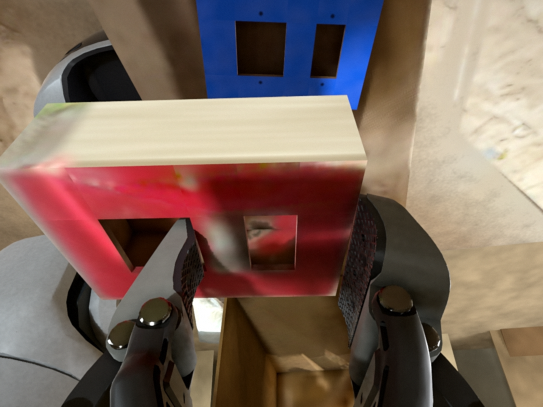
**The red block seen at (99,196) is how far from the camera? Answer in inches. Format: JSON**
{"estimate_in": 4.2}

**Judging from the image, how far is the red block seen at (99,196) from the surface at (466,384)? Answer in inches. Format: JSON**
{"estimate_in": 4.6}

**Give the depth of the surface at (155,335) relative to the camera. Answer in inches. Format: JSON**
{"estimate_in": 3.1}

